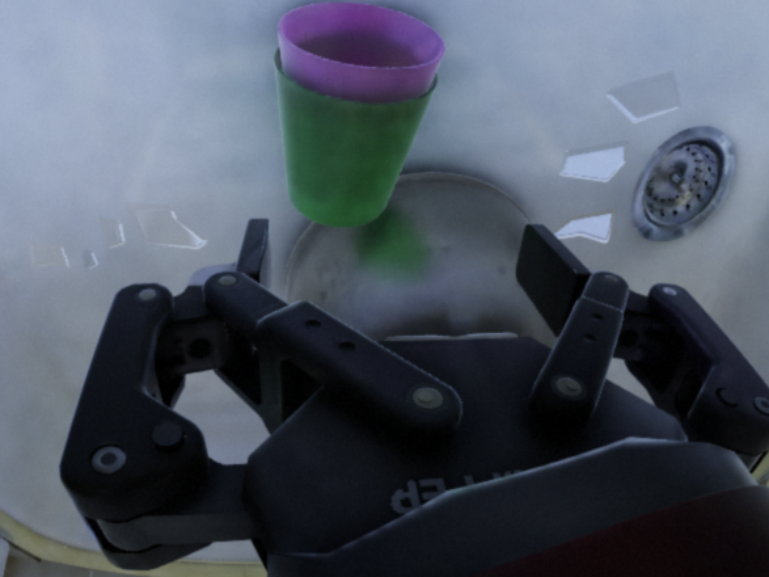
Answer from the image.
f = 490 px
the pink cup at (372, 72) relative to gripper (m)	left 0.004, then up 0.051, then forward 0.040
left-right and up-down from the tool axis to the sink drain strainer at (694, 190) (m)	right 0.304, then down 0.038
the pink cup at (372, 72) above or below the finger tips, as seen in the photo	above
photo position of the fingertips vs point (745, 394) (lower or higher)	higher
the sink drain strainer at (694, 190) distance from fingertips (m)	0.345
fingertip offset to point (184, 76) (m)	left 0.099, then up 0.043, then forward 0.121
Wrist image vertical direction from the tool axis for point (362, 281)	down
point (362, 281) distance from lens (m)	0.256
